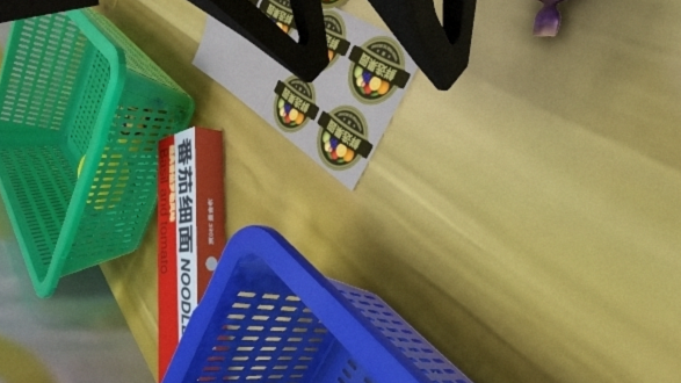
Work out how far the surface at column 176, row 160 is from the camera's viewpoint. Say it as you would aloud.
Nineteen inches.
Find which of the surface at column 375, row 36 and the green plastic basket at pixel column 91, row 121 lies farther from the camera.
The green plastic basket at pixel column 91, row 121.
Is the surface at column 312, row 151 more than 37 inches from where the picture was taken?
No.
